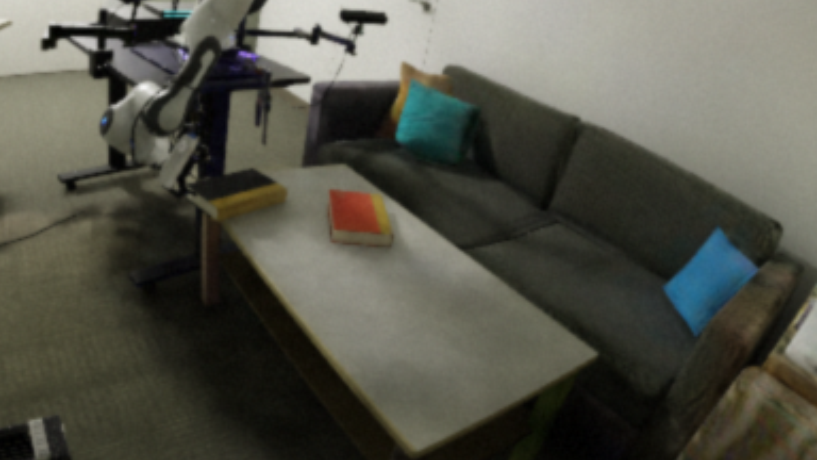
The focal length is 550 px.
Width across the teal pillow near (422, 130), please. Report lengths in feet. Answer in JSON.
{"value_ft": 1.0}
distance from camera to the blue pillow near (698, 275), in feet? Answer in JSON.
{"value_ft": 4.6}
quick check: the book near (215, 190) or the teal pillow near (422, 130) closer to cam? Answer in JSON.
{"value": "book"}
